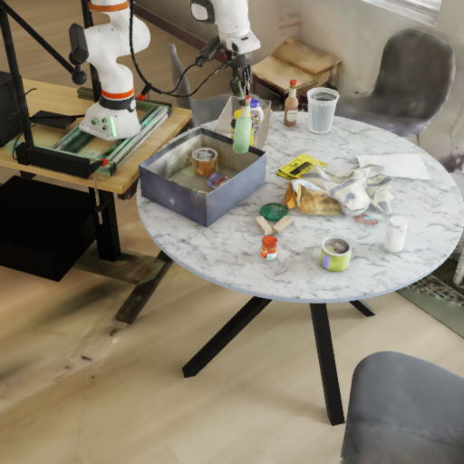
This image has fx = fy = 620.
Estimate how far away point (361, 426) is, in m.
1.682
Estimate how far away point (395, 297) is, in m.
2.702
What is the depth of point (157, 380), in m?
2.335
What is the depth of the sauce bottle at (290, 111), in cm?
238.9
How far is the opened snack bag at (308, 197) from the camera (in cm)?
187.1
